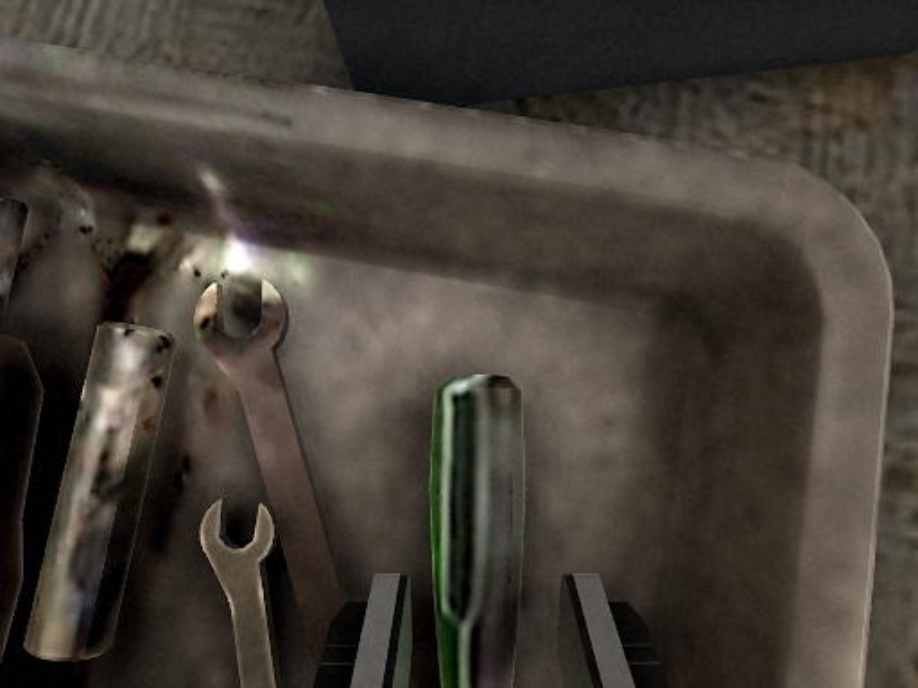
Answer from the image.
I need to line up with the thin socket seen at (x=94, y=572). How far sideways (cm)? Around 8.2 cm left.
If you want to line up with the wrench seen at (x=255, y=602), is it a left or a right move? Left, I think.
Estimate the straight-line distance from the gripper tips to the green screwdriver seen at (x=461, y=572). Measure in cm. Roughly 1.2 cm.
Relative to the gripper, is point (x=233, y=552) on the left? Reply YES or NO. YES.
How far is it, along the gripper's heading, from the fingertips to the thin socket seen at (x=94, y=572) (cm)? About 1.3 cm.
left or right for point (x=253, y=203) left
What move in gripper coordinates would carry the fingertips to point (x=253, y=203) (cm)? You'd move 5.4 cm left, 7.4 cm up and 5.9 cm forward.
